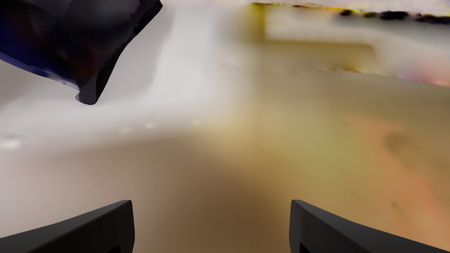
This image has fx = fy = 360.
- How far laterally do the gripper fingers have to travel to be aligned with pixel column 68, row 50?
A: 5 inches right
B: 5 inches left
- B
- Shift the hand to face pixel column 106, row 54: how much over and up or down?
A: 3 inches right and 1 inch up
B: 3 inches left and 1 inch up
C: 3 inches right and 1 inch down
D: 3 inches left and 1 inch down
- B
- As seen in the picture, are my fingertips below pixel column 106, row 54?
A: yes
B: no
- A
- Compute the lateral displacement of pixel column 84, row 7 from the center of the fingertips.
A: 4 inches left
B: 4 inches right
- A
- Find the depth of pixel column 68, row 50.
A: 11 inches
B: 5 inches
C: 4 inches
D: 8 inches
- A
